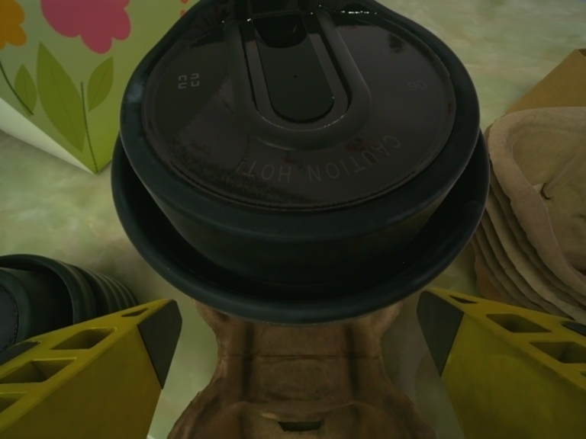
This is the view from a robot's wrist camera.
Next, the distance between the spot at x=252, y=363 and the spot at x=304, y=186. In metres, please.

0.102m

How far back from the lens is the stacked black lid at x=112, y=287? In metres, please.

0.140m

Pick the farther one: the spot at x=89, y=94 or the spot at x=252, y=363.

the spot at x=89, y=94

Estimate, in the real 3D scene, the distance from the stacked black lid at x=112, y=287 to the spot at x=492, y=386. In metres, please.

0.172m

